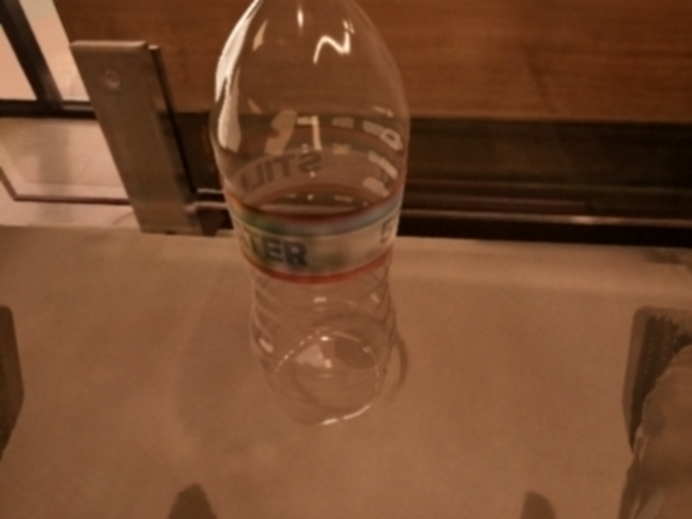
The spot at pixel (657, 299) is how far from the clear plastic water bottle near (329, 296)? They're about 24.8 cm apart.
Check which of the clear plastic water bottle near (329, 296) and the spot at pixel (441, 234) is farther from the camera. The more distant is the spot at pixel (441, 234).
How far does the camera sit from the spot at pixel (199, 242)? 32.0 cm, roughly.
